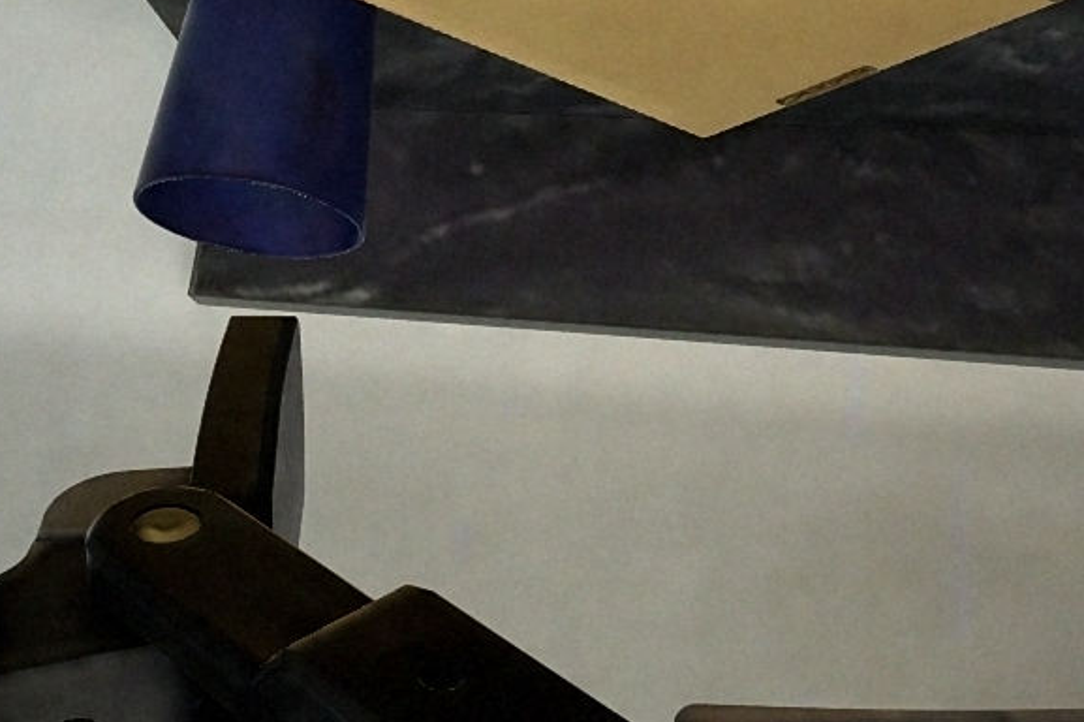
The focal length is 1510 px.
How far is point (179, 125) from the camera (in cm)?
50.7
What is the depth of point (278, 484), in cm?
12.8
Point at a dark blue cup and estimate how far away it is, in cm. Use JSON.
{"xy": [235, 160], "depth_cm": 49.4}
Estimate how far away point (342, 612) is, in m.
0.100
